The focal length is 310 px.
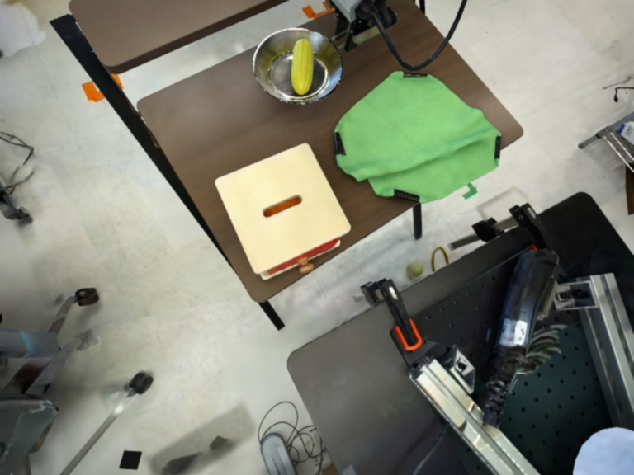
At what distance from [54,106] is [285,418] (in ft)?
5.152

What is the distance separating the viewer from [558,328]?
48.8cm

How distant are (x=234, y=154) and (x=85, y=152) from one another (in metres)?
1.089

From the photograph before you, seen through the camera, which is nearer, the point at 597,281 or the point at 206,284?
the point at 597,281

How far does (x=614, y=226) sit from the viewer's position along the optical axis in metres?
1.391

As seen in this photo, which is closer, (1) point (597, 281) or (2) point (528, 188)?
(1) point (597, 281)

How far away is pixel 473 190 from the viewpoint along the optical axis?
1.383 metres

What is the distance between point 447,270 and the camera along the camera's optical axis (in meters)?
0.508

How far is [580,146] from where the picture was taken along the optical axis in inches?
57.93

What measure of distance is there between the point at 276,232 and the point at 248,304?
2.699 ft

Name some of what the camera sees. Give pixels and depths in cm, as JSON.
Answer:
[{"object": "green cloth", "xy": [439, 151], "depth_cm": 59.6}, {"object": "wooden box", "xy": [303, 175], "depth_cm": 45.7}, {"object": "dark elongated cylinder", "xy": [537, 279], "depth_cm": 45.2}, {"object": "yellow corn cob", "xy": [300, 51], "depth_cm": 47.2}]

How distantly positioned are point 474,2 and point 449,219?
49.04 inches

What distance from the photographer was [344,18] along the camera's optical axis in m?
0.478

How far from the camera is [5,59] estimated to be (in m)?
1.371

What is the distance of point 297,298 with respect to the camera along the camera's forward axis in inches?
47.55

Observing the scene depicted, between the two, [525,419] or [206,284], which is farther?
[206,284]

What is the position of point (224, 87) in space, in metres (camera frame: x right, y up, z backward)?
(-0.180, 0.294, -0.614)

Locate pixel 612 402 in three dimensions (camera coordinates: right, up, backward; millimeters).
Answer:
(428, -239, -456)
